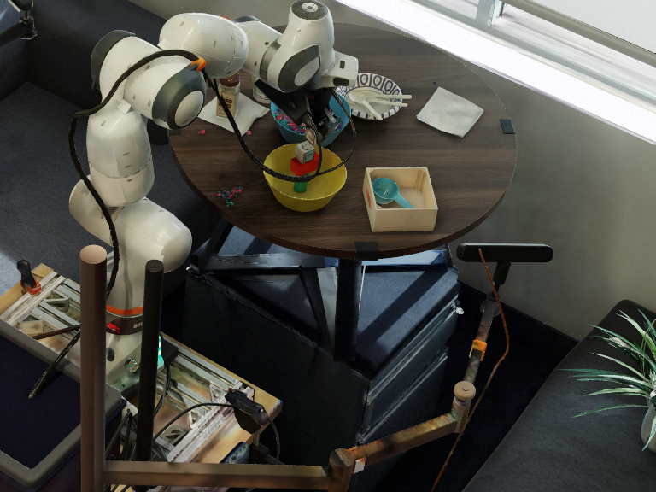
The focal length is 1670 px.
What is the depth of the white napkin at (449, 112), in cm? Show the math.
Actual size ≈ 12.0 cm
Edges: (427, 102), (473, 124)
Apparent size = √((473 − 427)² + (124 − 102)²) = 51 px
Depth = focal length × actual size ÷ apparent size = 1670 × 12.0 ÷ 51 = 392.9 cm
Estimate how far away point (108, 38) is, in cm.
284.1
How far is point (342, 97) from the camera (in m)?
3.669
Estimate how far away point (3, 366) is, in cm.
304.7
